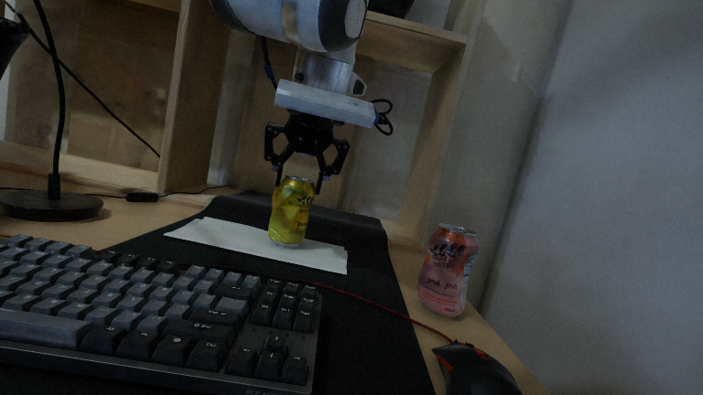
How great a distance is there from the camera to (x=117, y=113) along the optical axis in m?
0.886

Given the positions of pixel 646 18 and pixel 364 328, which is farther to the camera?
pixel 646 18

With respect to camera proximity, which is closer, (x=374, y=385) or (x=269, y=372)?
(x=269, y=372)

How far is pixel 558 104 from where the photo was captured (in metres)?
0.881

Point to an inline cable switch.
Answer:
(155,197)

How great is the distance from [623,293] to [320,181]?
61.1 centimetres

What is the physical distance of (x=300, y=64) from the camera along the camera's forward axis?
445mm

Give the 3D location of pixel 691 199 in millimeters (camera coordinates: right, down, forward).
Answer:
(564, 4, 515)

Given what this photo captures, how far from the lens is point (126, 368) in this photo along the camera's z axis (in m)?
0.207

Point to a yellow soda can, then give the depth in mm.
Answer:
[298, 205], 527 mm

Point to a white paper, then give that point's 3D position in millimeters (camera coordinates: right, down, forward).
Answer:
(252,243), at (-168, 78, 524)

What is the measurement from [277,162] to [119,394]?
0.367 meters

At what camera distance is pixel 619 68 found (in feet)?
2.326

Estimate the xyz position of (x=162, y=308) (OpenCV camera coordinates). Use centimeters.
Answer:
(-15.6, 9.2, 25.7)

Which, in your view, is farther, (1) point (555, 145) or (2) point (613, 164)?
(1) point (555, 145)

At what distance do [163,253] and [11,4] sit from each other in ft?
3.374

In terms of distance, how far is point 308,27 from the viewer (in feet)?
1.125

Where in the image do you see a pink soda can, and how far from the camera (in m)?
[463,245], 0.407 m

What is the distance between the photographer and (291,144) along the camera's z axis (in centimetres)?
50.4

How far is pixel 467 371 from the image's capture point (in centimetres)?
26.2

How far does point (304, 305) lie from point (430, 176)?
502mm

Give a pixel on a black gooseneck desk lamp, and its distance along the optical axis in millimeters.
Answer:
(64,201), 489 millimeters
